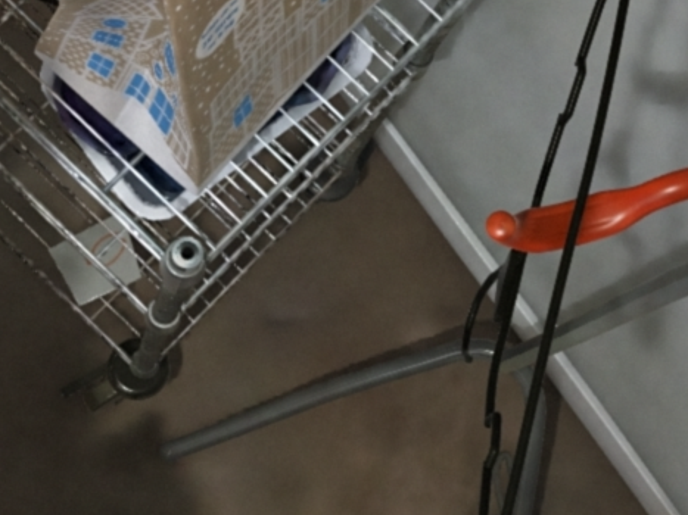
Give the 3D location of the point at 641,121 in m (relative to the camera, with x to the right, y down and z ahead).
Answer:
(0.298, -0.138, 1.564)

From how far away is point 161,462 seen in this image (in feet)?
7.007

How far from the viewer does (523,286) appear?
2.147 m

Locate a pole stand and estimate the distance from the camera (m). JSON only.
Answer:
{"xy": [603, 221], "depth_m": 0.788}

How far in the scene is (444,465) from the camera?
219.9 centimetres

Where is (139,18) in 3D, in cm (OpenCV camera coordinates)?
(-14.5, -17.0, 107.6)

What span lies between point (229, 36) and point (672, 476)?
1.265 metres

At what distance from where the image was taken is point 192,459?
2.144m

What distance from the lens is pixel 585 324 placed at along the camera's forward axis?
1602mm

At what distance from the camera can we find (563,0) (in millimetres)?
1544

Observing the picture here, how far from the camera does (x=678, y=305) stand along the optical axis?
1758 mm

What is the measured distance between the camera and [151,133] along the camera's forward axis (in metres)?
1.179

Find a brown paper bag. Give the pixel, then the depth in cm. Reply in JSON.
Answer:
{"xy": [159, 44], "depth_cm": 111.0}

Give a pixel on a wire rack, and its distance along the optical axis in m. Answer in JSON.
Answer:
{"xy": [333, 167], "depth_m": 2.007}
